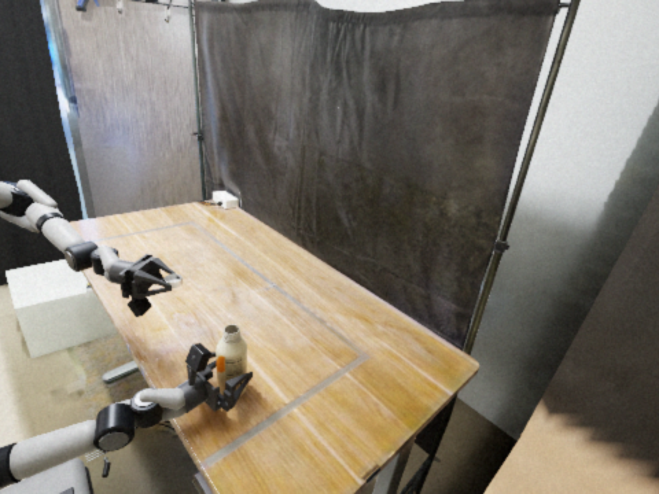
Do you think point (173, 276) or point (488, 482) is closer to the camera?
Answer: point (173, 276)
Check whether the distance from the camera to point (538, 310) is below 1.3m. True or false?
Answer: false
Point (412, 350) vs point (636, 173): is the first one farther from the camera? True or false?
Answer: false
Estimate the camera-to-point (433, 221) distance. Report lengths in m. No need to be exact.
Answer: 1.1
